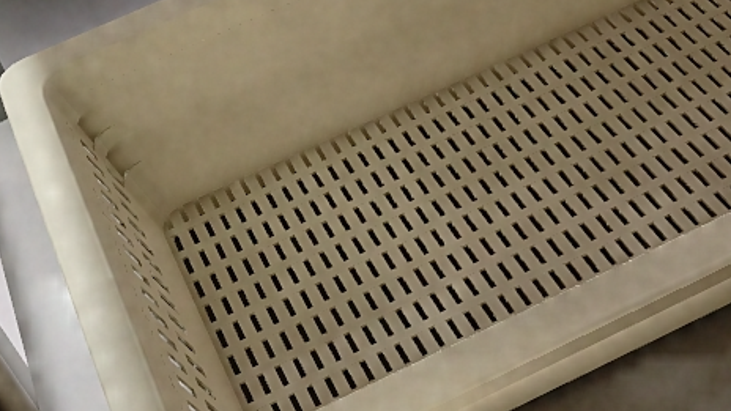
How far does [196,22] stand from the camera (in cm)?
70.3

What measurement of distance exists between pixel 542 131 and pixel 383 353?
186 mm

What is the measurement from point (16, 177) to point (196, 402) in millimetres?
324

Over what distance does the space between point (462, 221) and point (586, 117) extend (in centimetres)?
11.0

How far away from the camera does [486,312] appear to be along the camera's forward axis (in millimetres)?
677

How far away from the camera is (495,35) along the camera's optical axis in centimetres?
78.2

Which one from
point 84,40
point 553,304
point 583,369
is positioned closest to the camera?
point 553,304

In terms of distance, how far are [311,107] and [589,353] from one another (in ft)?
0.820

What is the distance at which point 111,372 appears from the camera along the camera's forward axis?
53.1cm

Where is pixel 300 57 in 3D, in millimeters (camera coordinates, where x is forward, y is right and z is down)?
(738, -41, -93)

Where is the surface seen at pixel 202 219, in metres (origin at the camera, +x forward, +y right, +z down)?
(0.744, -0.104, 0.009)

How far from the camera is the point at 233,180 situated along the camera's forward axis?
2.496 feet

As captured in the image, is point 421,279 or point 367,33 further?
point 367,33

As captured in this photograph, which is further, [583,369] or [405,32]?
[405,32]

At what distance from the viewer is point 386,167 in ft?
2.507

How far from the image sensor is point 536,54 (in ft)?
2.624

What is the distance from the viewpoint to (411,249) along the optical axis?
700 mm
